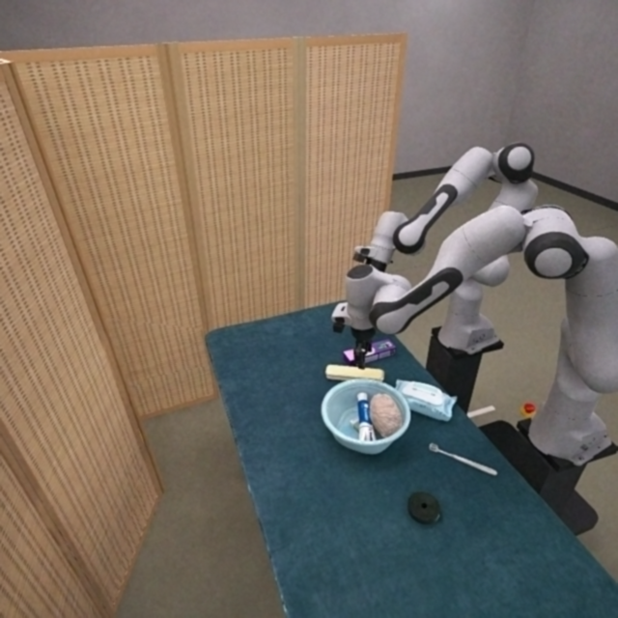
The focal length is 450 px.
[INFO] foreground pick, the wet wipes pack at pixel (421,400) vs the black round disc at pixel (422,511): The black round disc
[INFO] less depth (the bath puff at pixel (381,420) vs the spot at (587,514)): The bath puff at pixel (381,420)
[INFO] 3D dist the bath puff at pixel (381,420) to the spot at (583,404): 20.2 inches
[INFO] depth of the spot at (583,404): 44.7 inches
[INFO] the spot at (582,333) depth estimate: 40.5 inches
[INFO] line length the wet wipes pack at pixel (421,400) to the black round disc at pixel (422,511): 14.0 inches
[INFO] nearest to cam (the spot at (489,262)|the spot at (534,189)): The spot at (489,262)
